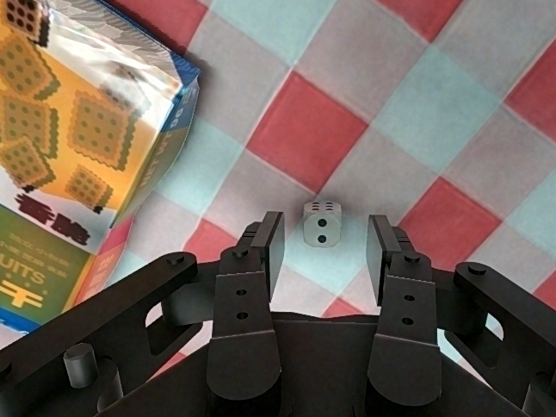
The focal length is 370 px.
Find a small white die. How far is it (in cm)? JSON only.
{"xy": [323, 214], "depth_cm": 16.0}
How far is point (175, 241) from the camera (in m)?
0.185
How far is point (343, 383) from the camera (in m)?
0.069
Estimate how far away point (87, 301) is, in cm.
9.0
